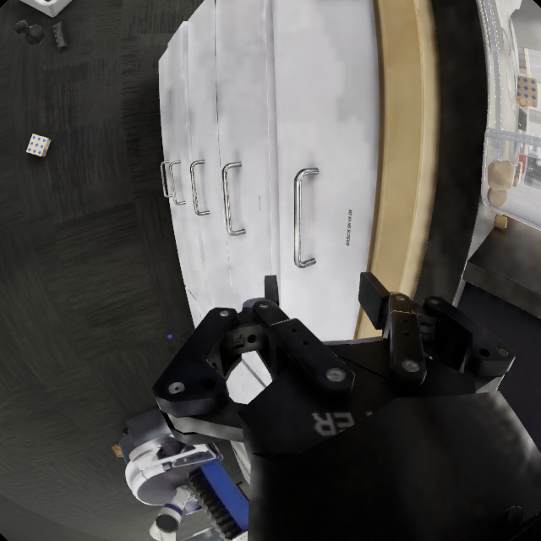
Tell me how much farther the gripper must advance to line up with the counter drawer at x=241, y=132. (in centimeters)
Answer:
20.6 centimetres
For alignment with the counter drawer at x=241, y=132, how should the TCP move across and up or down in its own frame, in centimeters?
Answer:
left: 6.9 centimetres and up: 12.9 centimetres
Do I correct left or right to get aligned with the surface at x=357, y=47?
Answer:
right
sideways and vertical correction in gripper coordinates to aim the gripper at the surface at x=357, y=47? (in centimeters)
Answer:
right: 4.1 centimetres and up: 18.8 centimetres
